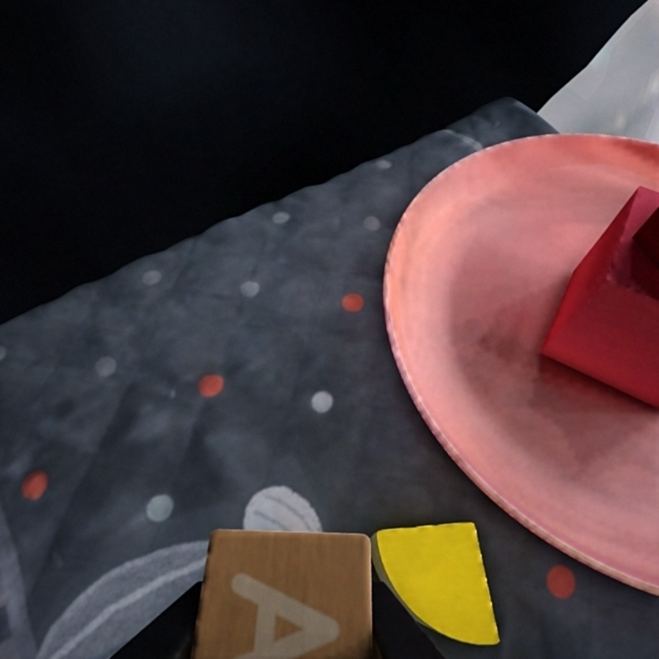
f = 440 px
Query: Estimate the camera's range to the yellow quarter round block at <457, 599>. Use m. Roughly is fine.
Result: Roughly 0.12 m.
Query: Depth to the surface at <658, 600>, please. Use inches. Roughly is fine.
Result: Roughly 6 in.
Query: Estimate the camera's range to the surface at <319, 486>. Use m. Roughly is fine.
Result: Roughly 0.16 m.
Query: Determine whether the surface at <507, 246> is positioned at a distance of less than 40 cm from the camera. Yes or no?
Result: Yes.
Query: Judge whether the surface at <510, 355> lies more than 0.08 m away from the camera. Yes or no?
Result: Yes.
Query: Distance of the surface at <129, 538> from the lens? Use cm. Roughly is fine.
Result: Roughly 15 cm.
